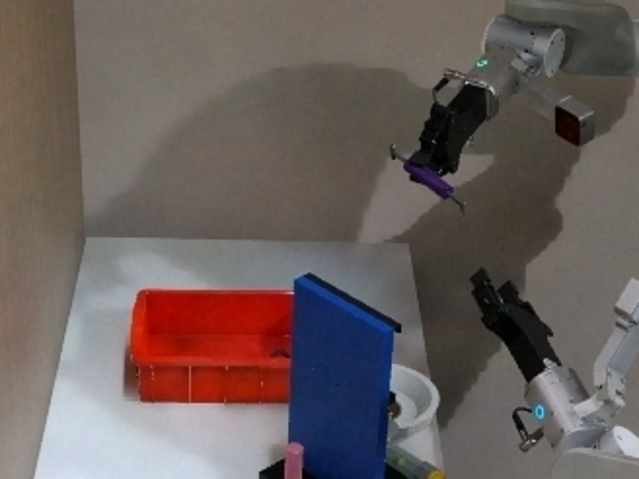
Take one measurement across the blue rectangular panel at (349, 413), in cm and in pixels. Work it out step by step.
Physical span: about 17.2 cm
Edge pixels: (288, 413), (434, 413)
Span in pixels = 434 - 288 = 146 px
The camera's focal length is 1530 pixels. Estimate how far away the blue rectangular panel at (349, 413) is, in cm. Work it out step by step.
Depth = focal length * physical span / span in pixels = 1530 * 17.2 / 146 = 180.2 cm
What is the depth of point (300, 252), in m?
2.340
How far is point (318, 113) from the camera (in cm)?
226.3
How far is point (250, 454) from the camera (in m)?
1.893
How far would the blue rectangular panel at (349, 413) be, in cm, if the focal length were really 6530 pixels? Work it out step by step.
Depth = focal length * physical span / span in pixels = 6530 * 17.2 / 146 = 769.3 cm
